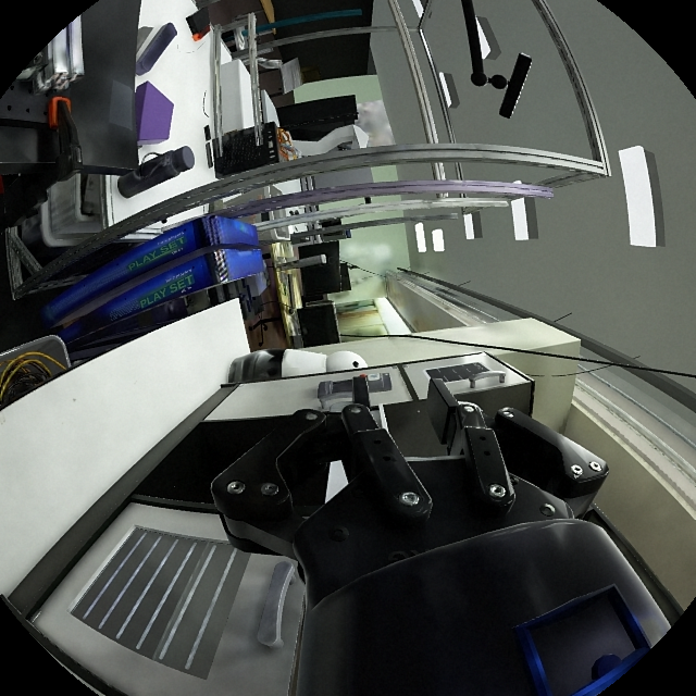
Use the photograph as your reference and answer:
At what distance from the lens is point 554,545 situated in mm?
29

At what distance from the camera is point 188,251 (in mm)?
714

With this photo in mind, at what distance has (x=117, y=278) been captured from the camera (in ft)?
2.42

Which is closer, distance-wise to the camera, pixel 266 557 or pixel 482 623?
pixel 482 623

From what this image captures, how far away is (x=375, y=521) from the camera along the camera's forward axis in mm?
67

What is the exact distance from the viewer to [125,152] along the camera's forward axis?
26.8 cm

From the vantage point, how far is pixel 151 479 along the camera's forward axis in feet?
1.40

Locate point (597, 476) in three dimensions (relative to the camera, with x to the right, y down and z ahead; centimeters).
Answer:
(8.6, 4.4, 6.9)

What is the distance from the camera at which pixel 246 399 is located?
0.78 metres

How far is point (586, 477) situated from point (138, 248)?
1.02m

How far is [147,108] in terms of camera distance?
1.772ft

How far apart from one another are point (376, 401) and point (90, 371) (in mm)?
605

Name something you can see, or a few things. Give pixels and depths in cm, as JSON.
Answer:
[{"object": "black flask", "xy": [152, 166], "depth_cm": 57.0}, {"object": "cable", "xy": [22, 382], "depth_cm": 34.2}, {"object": "blue carton", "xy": [225, 260], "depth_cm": 78.5}]

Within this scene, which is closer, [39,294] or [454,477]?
[454,477]

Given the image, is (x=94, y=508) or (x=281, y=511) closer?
(x=281, y=511)

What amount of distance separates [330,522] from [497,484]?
0.05m

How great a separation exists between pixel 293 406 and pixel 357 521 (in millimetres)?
649

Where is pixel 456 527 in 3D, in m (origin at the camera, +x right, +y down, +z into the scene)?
(0.028, 0.047, 0.063)
